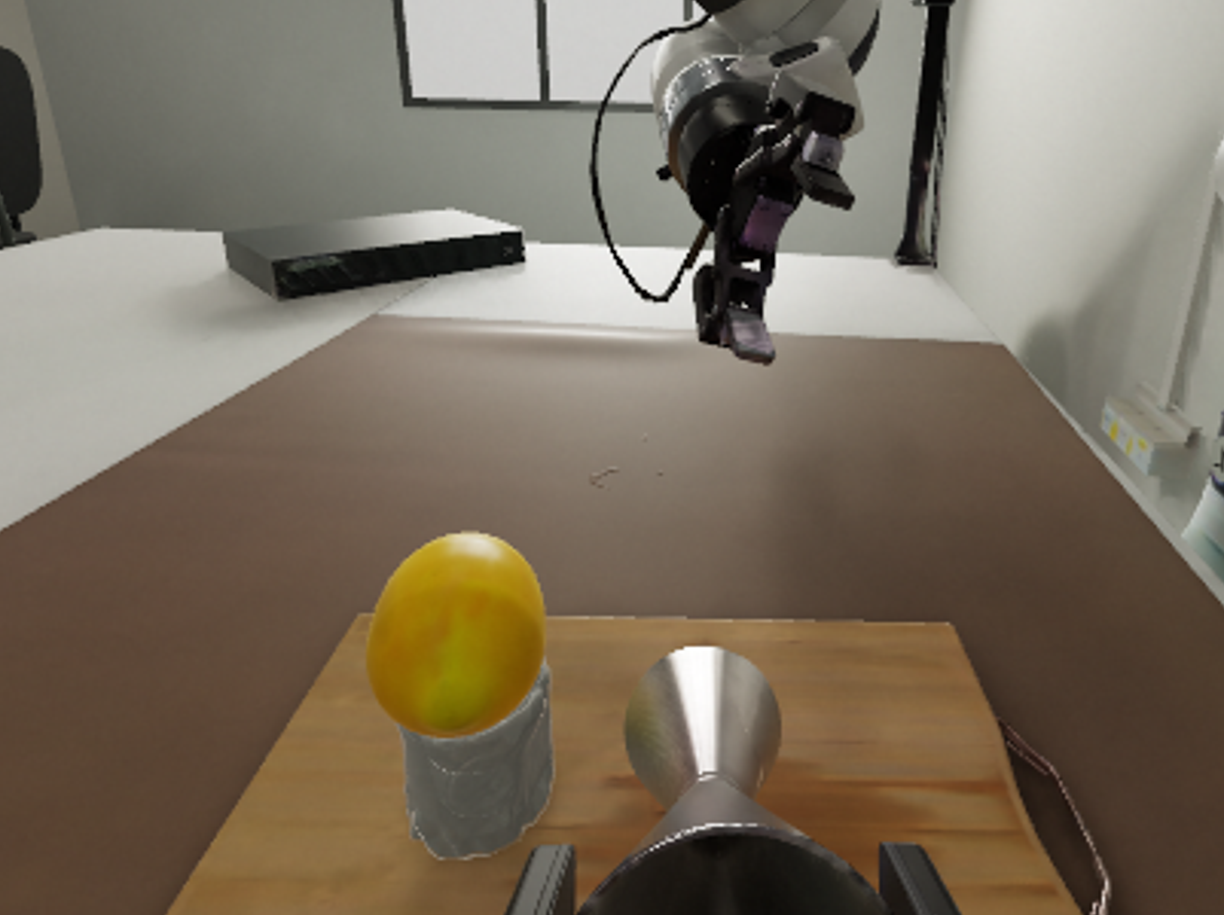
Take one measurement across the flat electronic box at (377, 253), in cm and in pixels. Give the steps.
Actual size ~ 43.3 cm
Edges: (232, 268), (524, 239)
Apparent size = sqrt((524 - 232)**2 + (268 - 239)**2) = 293 px
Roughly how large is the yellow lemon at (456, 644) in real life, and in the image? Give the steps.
Actual size ~ 7.3 cm
Edges: (456, 534), (456, 737)
Apparent size = 737 - 534 = 203 px
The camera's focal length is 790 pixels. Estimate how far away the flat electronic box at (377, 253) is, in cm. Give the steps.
Distance from the camera = focal length * actual size / apparent size = 790 * 43.3 / 293 = 116.7 cm
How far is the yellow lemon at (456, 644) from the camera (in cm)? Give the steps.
Distance from the camera = focal length * actual size / apparent size = 790 * 7.3 / 203 = 28.4 cm
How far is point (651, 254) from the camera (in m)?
1.402
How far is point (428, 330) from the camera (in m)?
0.952
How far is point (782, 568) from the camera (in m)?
0.506
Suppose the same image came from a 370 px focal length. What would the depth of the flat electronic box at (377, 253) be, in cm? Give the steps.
Distance from the camera = focal length * actual size / apparent size = 370 * 43.3 / 293 = 54.7 cm
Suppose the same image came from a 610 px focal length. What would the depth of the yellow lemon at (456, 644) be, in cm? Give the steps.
Distance from the camera = focal length * actual size / apparent size = 610 * 7.3 / 203 = 21.9 cm
